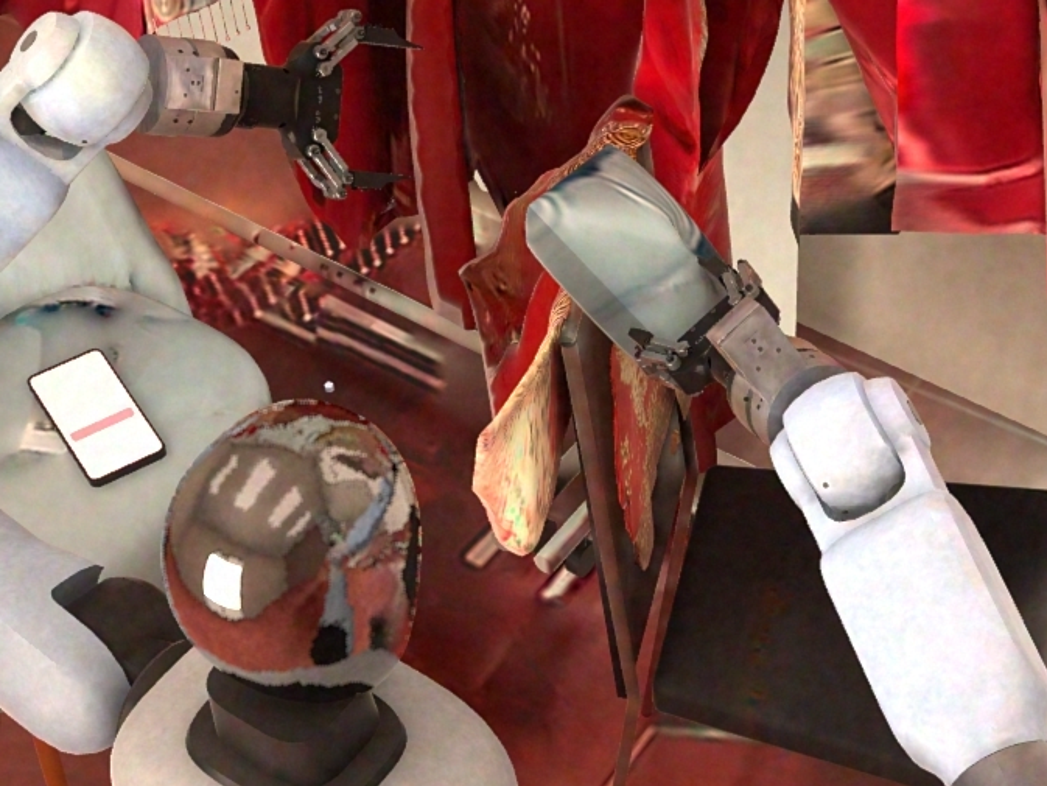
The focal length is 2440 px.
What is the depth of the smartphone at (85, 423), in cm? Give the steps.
Physical size ~ 8.8 cm
Edge pixels: (60, 440), (131, 395)
Size in pixels = sqrt((131 - 60)**2 + (440 - 395)**2) = 84 px
Depth = focal length * physical size / size in pixels = 2440 * 8.8 / 84 = 255.6 cm
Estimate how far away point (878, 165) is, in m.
2.164
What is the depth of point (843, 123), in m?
2.121
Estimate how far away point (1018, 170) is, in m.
2.035
